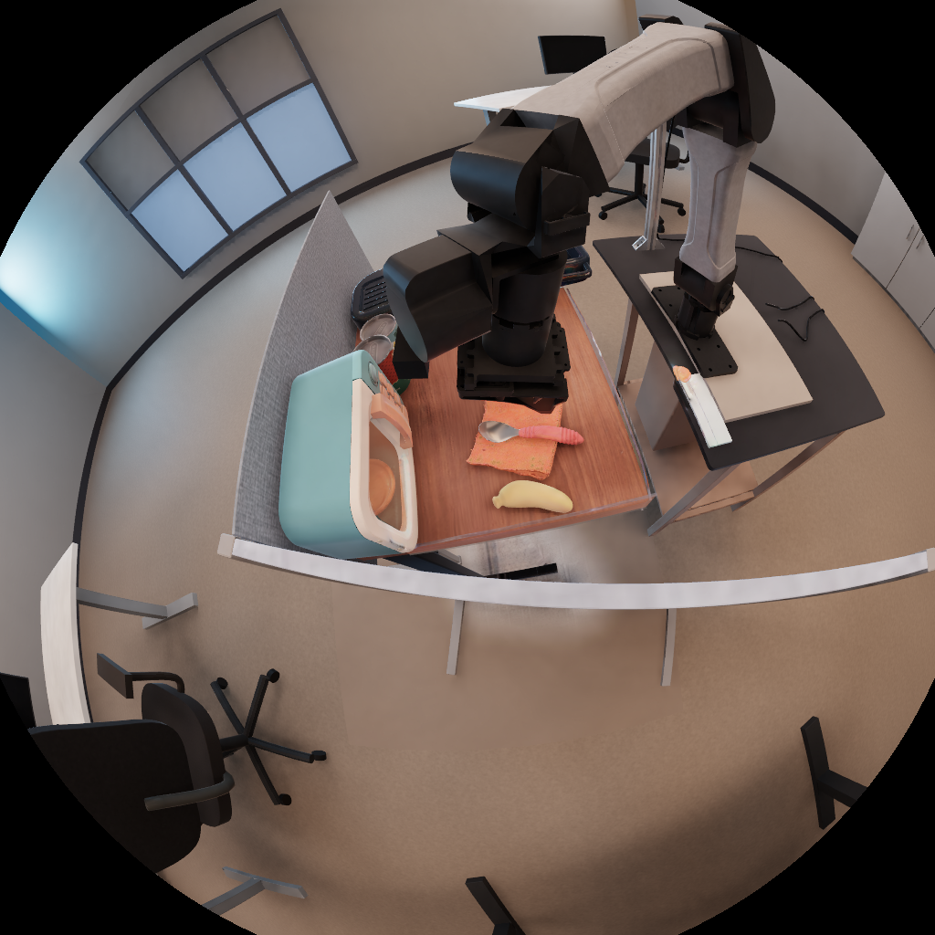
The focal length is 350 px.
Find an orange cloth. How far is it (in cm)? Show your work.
Location: (532, 460)
Edge pixels: (474, 444), (553, 461)
Size in pixels = sqrt((553 - 474)^2 + (461 - 444)^2) = 81 px
True size ≈ 10.5 cm
Depth = focal length * true size / size in pixels = 350 * 10.5 / 81 = 45.4 cm
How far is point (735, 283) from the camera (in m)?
0.477
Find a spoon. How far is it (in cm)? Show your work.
Location: (502, 434)
Edge pixels: (479, 431), (580, 434)
Size in pixels = sqrt((580 - 479)^2 + (434 - 431)^2) = 101 px
True size ≈ 13.1 cm
Depth = focal length * true size / size in pixels = 350 * 13.1 / 101 = 45.4 cm
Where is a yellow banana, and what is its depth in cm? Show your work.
Location: (515, 490)
Edge pixels: (499, 493), (568, 498)
Size in pixels = sqrt((568 - 499)^2 + (498 - 493)^2) = 69 px
True size ≈ 8.0 cm
Depth = focal length * true size / size in pixels = 350 * 8.0 / 69 = 40.6 cm
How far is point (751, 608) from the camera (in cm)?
83.2
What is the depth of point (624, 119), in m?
0.118
